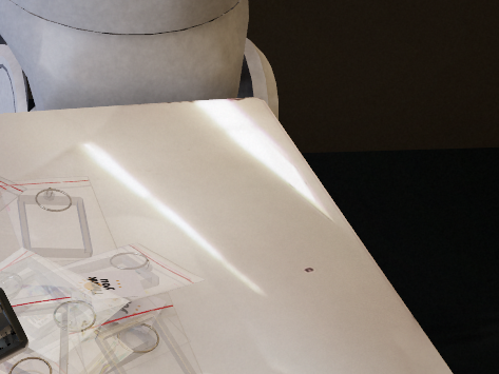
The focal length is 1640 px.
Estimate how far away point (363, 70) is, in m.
2.807
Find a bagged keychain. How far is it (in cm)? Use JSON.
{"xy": [41, 222], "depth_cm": 109.1}
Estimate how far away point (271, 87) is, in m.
1.461
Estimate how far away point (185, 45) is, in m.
1.334
